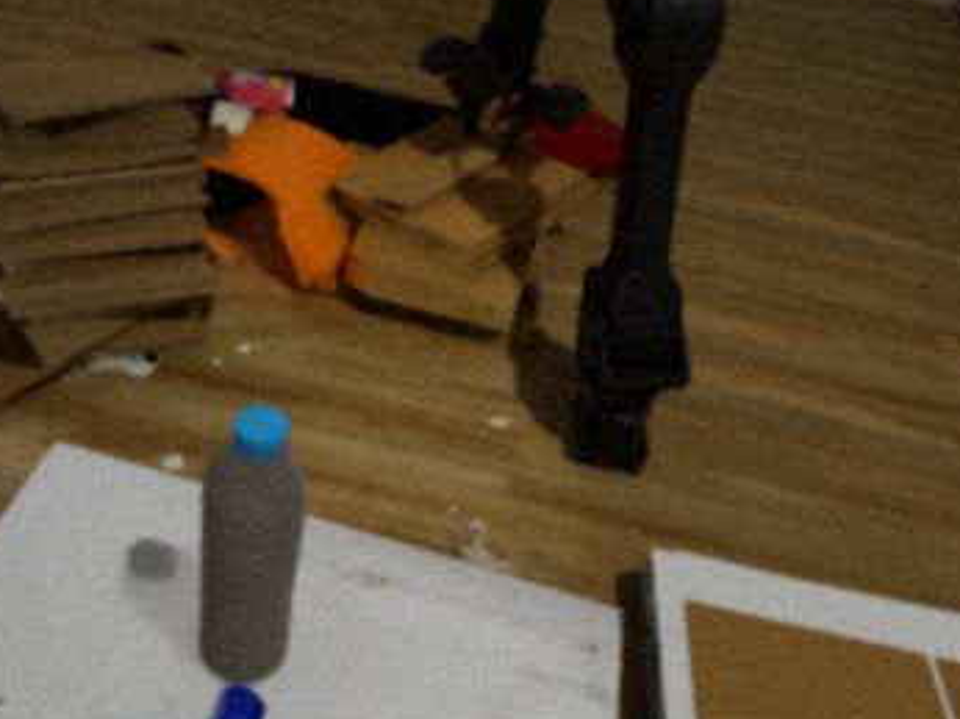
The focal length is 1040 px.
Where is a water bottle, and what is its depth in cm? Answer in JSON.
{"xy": [248, 623], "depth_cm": 65.1}
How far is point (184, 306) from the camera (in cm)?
93.3
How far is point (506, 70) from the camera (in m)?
1.041
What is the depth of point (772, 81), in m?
1.772
